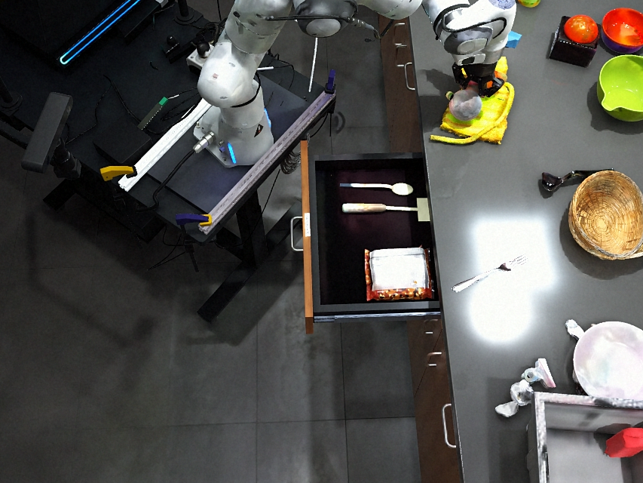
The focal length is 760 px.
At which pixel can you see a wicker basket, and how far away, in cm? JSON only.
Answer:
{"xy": [619, 223], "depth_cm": 185.7}

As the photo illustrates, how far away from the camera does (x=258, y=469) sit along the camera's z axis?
2.49 metres

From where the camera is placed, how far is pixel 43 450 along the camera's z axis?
2518 millimetres

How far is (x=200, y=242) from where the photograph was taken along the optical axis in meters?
1.94

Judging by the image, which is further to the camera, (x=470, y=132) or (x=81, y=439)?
(x=81, y=439)

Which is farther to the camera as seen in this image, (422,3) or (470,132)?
(470,132)

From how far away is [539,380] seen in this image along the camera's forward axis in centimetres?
168.5

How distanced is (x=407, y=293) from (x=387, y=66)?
1368mm

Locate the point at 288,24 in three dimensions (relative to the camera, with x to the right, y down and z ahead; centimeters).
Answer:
(-14.8, -96.7, 337.4)

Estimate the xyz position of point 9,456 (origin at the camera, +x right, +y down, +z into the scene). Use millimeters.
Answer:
(-1028, 707, 2510)

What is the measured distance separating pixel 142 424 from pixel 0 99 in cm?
113.6

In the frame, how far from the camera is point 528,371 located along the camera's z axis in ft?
5.48

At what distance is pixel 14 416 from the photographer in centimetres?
257.1

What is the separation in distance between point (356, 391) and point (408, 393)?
0.18m

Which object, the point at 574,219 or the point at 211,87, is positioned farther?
the point at 574,219

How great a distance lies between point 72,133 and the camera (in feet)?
6.87

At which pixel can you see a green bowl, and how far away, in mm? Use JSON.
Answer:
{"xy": [630, 90], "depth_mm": 2058}

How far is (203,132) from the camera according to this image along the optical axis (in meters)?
2.04

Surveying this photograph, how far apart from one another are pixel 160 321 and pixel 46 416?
491mm
